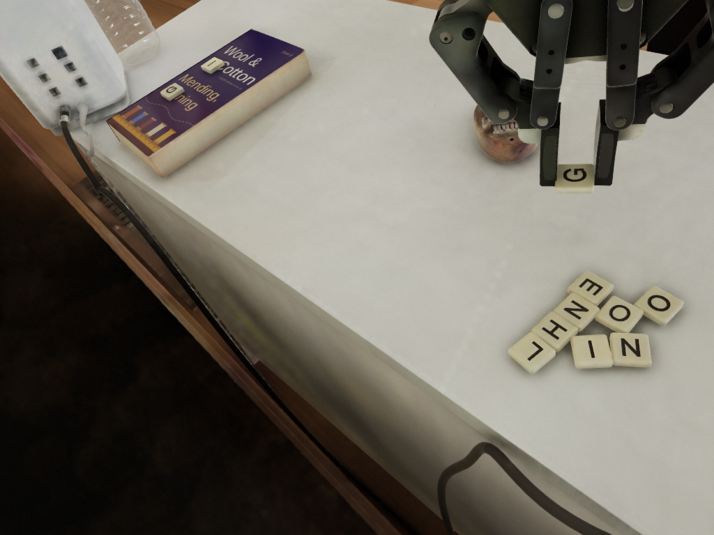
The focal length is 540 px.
**Question:** Tell me whether the purple paperback book at (183, 134) is closer to the camera than the black power cable at (572, 520). Write 1 for yes and 0 for no.
**Answer:** 0

**Question:** Tell me whether the spot at pixel (31, 218) is closer to the camera than the spot at pixel (349, 132). Write 1 for yes and 0 for no.
**Answer:** 0

**Question:** Tell me whether the spot at pixel (455, 375) is closer to the camera than the spot at pixel (181, 336). Write 1 for yes and 0 for no.
**Answer:** 1

**Question:** Tell me whether the spot at pixel (577, 281) is closer to the camera than the spot at pixel (53, 458). Write 1 for yes and 0 for no.
**Answer:** 1

**Question:** Tell me how far into the scene the spot at pixel (708, 116) sits, measured from the camera. (Unit: cm)
**Answer:** 40.0 cm

**Question:** Distance from the black power cable at (572, 520) to the purple paperback book at (183, 134), in cm?
**Answer:** 43.6 cm

**Question:** How far does the spot at pixel (53, 458) sit from the spot at pixel (349, 132), in cm?
**Answer:** 99.0 cm

